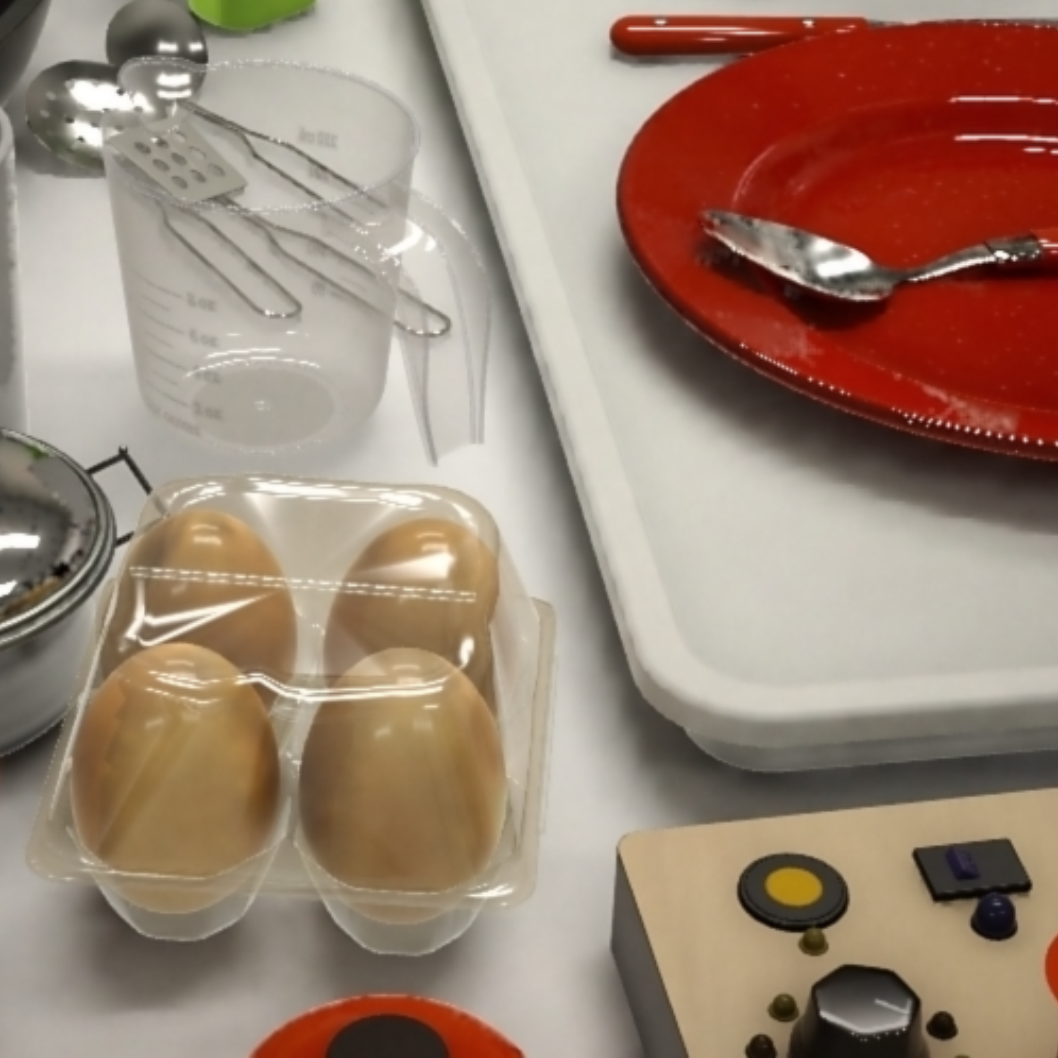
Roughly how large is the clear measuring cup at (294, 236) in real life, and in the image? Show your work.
Physical size ≈ 10.8 cm
Opposite edges: (287, 456), (300, 61)
Apparent size = sqrt((300 - 287)^2 + (456 - 61)^2) = 395 px
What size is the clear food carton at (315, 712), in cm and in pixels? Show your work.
Physical size ≈ 10.8 cm
Opposite edges: (72, 695), (554, 730)
Apparent size = sqrt((554 - 72)^2 + (730 - 695)^2) = 483 px
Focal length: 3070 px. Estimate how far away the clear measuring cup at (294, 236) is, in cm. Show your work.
Depth = focal length * physical size / apparent size = 3070 * 10.8 / 395 = 83.9 cm
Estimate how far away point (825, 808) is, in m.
0.704
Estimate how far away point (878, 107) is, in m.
0.967
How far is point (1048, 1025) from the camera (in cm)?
60.6
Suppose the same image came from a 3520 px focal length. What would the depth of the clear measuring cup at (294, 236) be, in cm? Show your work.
Depth = focal length * physical size / apparent size = 3520 * 10.8 / 395 = 96.2 cm
